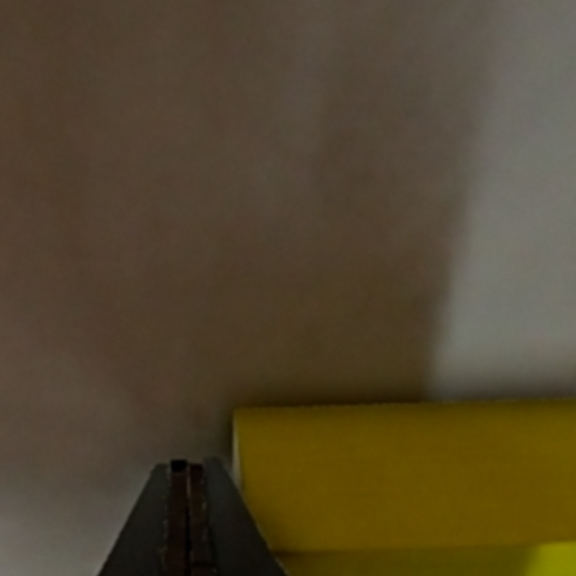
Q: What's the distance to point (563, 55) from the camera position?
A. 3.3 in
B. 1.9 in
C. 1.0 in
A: A
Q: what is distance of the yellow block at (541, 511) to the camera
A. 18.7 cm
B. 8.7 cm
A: B
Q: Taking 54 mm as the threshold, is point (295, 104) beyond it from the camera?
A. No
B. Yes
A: B
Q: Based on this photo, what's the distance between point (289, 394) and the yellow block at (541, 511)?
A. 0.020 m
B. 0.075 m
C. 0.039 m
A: C
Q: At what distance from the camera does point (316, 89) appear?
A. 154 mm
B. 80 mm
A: B
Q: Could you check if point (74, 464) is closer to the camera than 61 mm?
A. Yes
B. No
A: B
